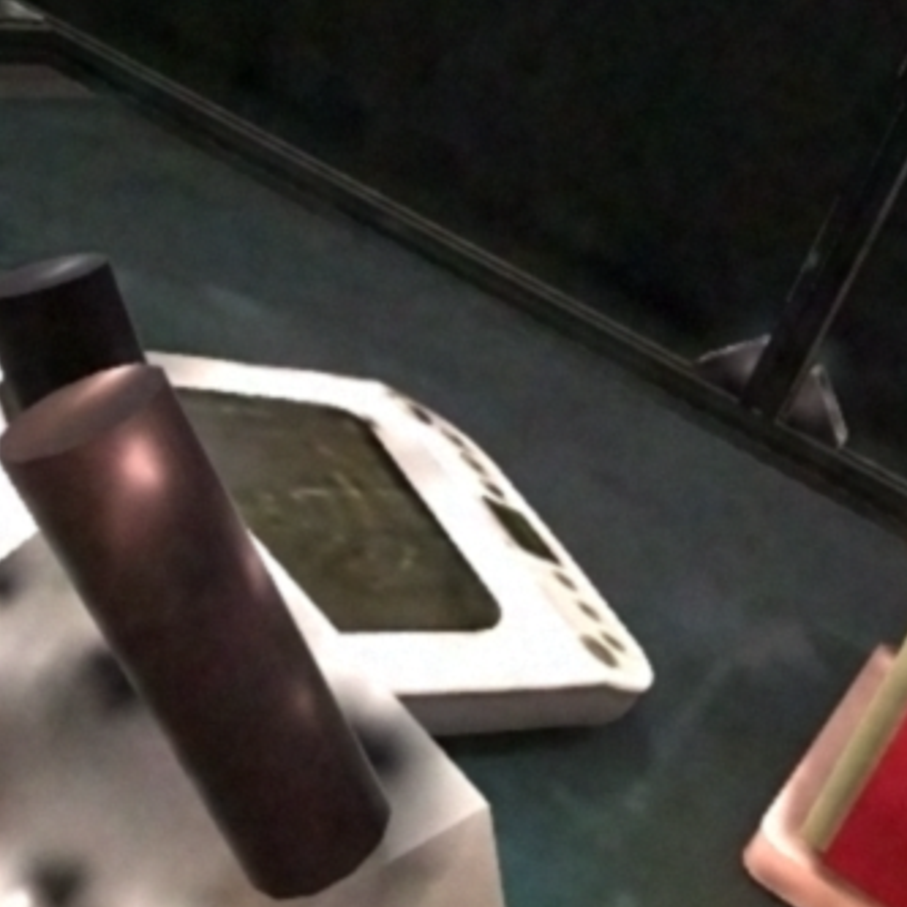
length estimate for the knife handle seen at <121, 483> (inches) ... 2.2
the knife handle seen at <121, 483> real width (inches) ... 0.6
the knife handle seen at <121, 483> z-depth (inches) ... 4.7
